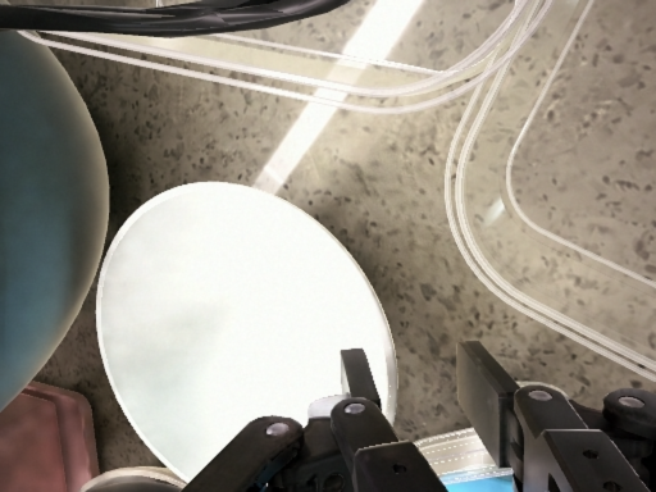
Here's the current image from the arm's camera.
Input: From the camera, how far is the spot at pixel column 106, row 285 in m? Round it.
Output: 0.21 metres
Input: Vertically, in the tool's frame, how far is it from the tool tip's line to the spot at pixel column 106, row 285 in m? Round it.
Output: Up 0.02 metres
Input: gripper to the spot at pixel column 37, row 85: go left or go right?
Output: Left
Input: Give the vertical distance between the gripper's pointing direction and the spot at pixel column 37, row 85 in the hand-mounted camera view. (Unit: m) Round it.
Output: Up 0.10 metres
